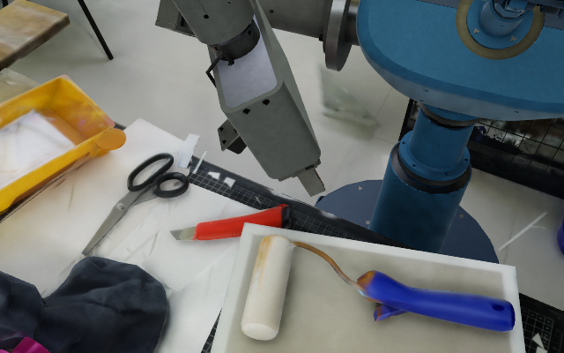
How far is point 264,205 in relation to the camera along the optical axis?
2.592 ft

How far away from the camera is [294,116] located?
0.382 meters

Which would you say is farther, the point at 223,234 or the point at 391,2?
the point at 223,234

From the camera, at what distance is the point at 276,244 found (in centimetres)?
57.3

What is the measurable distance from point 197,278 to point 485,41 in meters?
0.447

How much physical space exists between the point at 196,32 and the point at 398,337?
359 millimetres

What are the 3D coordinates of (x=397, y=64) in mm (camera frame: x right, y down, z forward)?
(131, -127, 620)

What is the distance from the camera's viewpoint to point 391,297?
21.51 inches

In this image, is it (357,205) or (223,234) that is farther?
(357,205)

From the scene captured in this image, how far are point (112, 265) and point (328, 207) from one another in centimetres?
84.4

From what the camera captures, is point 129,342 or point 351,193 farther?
point 351,193

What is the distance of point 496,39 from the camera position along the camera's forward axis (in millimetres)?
595

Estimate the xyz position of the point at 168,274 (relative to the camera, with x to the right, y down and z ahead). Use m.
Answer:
(-0.147, 0.127, 0.708)

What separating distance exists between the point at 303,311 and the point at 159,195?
31.8cm

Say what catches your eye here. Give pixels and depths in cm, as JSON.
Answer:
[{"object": "white paper strip", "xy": [184, 149], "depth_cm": 85.5}, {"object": "red utility cutter", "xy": [212, 227], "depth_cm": 74.0}, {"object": "paint roller", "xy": [367, 285], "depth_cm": 54.8}, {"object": "scissors", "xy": [137, 193], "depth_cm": 78.8}]

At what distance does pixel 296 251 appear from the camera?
61.3 cm

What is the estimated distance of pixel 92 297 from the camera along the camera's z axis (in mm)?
637

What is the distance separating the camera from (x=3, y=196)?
73.4 cm
